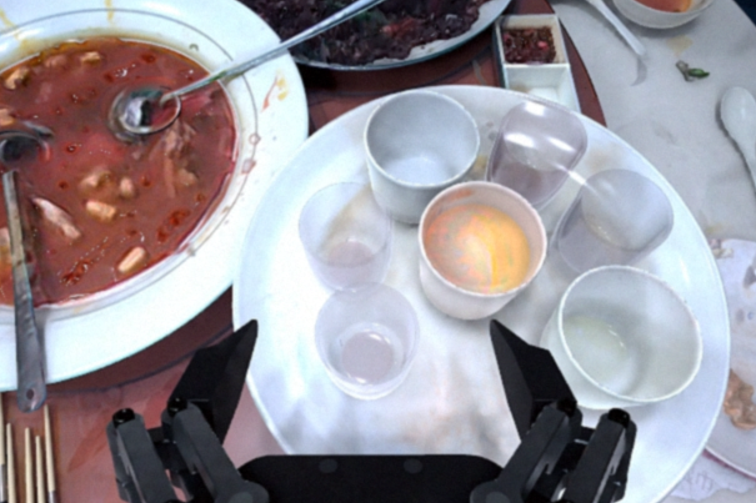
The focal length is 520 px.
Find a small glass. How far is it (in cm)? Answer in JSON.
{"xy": [637, 207], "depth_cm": 33.0}
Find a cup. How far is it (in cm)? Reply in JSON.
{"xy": [472, 273], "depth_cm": 30.7}
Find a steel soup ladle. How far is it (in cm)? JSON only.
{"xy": [26, 396], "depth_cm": 31.5}
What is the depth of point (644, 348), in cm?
31.4
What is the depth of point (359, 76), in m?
0.546
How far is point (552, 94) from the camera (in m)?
0.526
